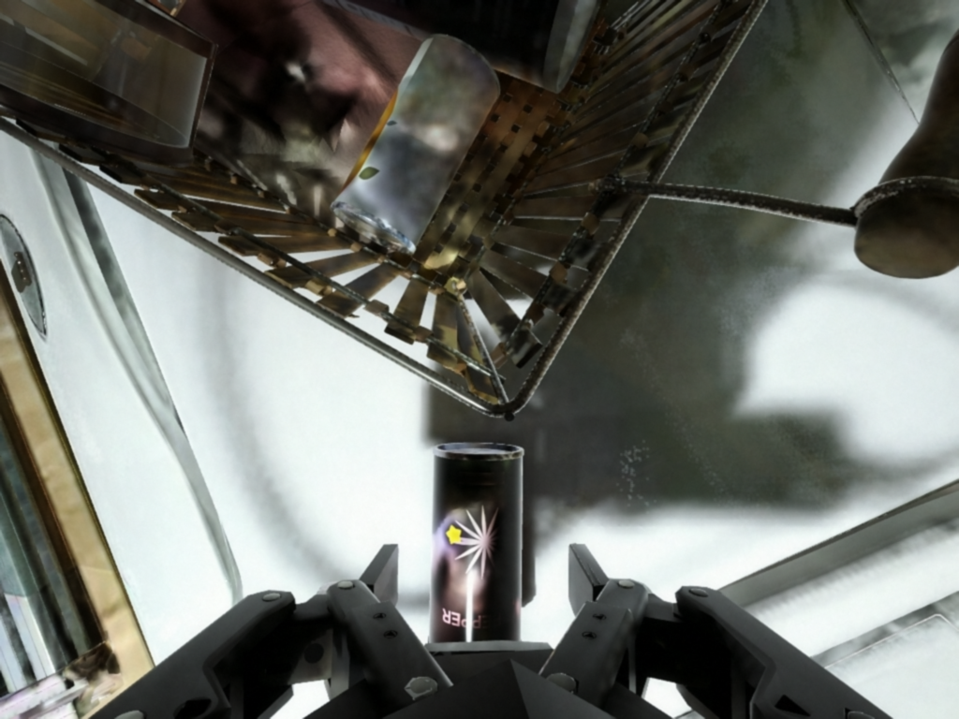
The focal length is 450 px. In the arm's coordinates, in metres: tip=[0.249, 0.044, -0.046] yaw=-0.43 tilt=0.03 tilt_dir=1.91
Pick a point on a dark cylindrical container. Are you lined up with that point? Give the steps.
Dark cylindrical container: pixel (484, 498)
Going straight down, the gripper lands at: (484, 558)
Error right in the picture ≈ 0.000 m
Error up in the picture ≈ 0.024 m
Picture right, in the arm's axes = (cos(yaw), sin(yaw)) = (cos(-0.43), sin(-0.43)) = (0.909, -0.417)
Picture up, in the arm's axes = (-sin(yaw), cos(yaw)) = (0.417, 0.909)
Move = error right × picture right + error up × picture up = 0.000 × (0.909, -0.417) + 0.024 × (0.417, 0.909) = (0.010, 0.022) m
Goal = tip + move = (0.249, 0.044) + (0.010, 0.022) = (0.259, 0.066) m
Distance to move = √(0.010² + 0.022²) = 0.024 m
Lined up (within 0.02 m)? 0.024 ≥ 0.02, so no
